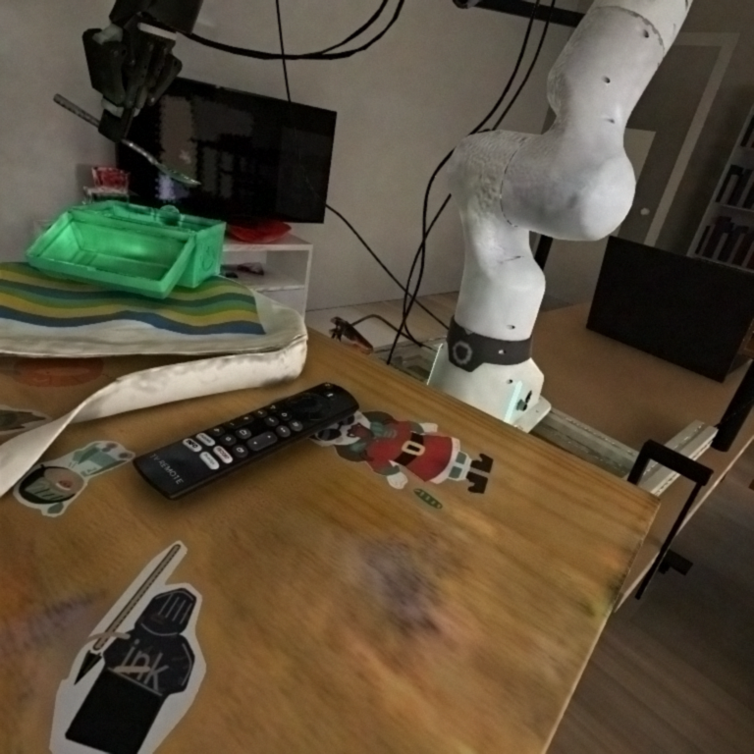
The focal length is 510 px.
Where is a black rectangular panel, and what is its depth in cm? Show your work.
Pixel: (676, 304)
Edges: (662, 359), (691, 257)
Span in the image = √((691 - 662)² + (359 - 257)²) = 106 px
Real span ≈ 26.7 cm
Distance from the camera = focal length × real span / span in the image = 510 × 26.7 / 106 = 128.5 cm
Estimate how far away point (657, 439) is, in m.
0.907
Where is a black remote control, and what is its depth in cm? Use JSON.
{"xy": [272, 424], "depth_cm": 32.0}
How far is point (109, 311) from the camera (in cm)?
46.3
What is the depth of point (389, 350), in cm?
96.9
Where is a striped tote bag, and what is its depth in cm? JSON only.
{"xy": [258, 323], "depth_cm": 49.3}
